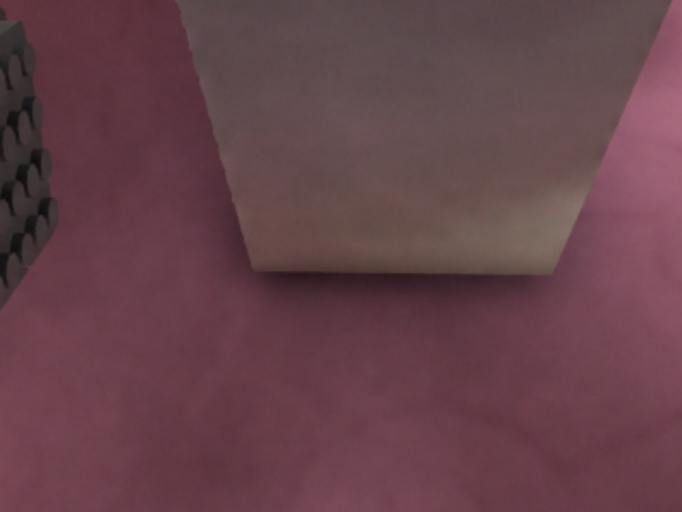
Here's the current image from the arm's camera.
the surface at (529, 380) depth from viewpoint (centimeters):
16.9
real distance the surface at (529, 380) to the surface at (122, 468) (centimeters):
6.7
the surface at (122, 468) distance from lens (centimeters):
16.4
